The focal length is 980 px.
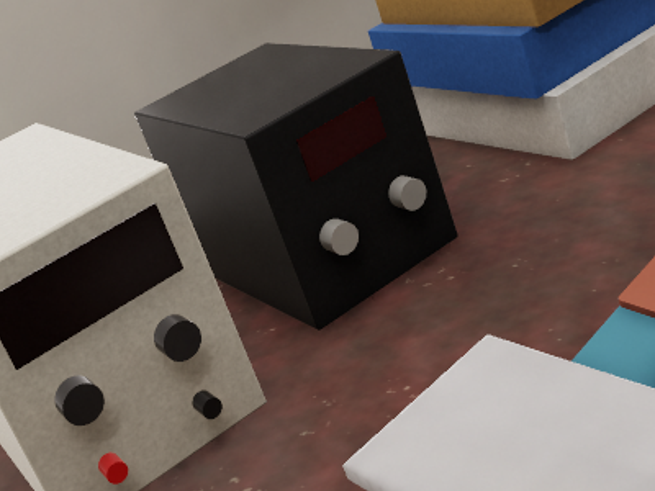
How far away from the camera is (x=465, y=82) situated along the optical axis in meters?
0.742

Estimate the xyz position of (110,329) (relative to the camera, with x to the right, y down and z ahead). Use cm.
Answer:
(-11.1, 4.3, 49.7)

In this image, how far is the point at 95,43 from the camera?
858 mm

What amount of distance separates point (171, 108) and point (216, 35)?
0.321 meters

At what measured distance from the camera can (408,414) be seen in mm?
444

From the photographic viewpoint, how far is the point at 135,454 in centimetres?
52.1

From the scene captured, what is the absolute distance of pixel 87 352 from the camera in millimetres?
493

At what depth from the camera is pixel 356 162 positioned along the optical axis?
1.976 ft

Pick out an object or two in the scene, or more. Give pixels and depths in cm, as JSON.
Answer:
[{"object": "blue box", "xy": [523, 76], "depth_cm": 69.0}, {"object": "black box", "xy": [298, 136], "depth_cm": 57.4}]

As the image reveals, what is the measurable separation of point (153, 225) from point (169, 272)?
1.10 inches

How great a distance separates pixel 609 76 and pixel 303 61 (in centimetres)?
22.2

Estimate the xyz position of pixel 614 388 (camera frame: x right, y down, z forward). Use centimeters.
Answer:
(11.3, 5.6, 41.2)

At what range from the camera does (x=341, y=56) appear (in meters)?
0.633

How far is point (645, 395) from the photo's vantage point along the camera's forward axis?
40.4 centimetres

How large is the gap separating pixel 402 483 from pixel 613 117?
404 millimetres
